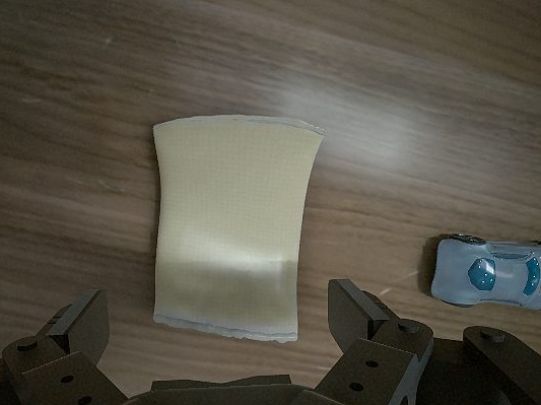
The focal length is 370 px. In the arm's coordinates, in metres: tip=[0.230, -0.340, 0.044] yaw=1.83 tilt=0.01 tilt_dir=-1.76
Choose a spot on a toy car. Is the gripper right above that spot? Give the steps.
Toy car: at (492, 264)
Going straight down, the gripper lands at: (218, 283)
Error right in the image ≈ 0.129 m
Error up in the image ≈ 0.003 m
Image right, in the arm's axes = (cos(yaw), sin(yaw)) = (cos(1.83), sin(1.83)) = (-0.256, 0.967)
Image up, in the arm's axes = (-sin(yaw), cos(yaw)) = (-0.967, -0.256)
Move = error right × image right + error up × image up = 0.129 × (-0.256, 0.967) + 0.003 × (-0.967, -0.256) = (-0.036, 0.124) m
New position = tip + move = (0.230, -0.340) + (-0.036, 0.124) = (0.194, -0.216) m
Distance to move = √((-0.036)² + 0.124²) = 0.129 m
Lined up (within 0.02 m)? 0.129 ≥ 0.02, so no
